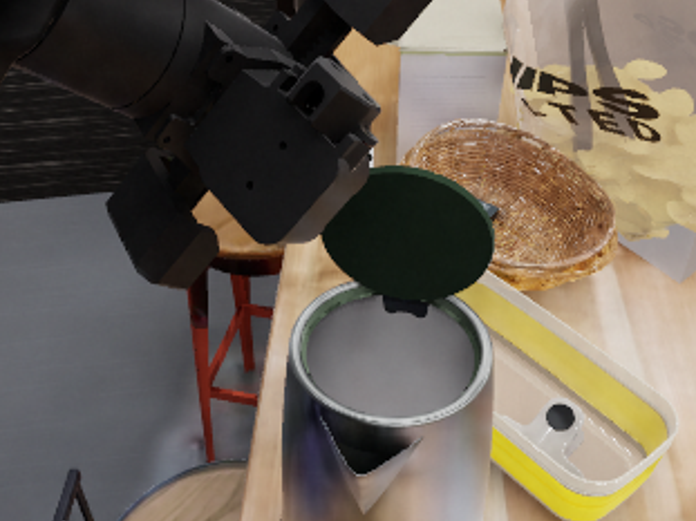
How far do you reckon the silver metal pitcher at pixel <386, 506> is from the point at <151, 242>? Reply in plain English. -> The vector from the silver metal pitcher at pixel <386, 506> to the point at <151, 242> has a length of 21.9 cm.
distance from camera to the point at <151, 242>? Reply in plain English. -> Judging by eye, the point at <151, 242> is 37.1 cm from the camera.
which is deeper the silver metal pitcher at pixel <386, 506> or the brown basket at pixel <538, 182>
Reply in plain English. -> As for the silver metal pitcher at pixel <386, 506> and the brown basket at pixel <538, 182>, the farther away is the brown basket.
How far is the point at <204, 130> from me, looking through this camera? Reply in plain English. -> Looking through the camera, the point at <204, 130> is about 32.0 cm away.
For the log: distance between the point at <204, 130> and the brown basket at pixel <538, 182>? Reply in plain English. -> The real-world distance between the point at <204, 130> and the brown basket at pixel <538, 182> is approximately 62.0 cm.
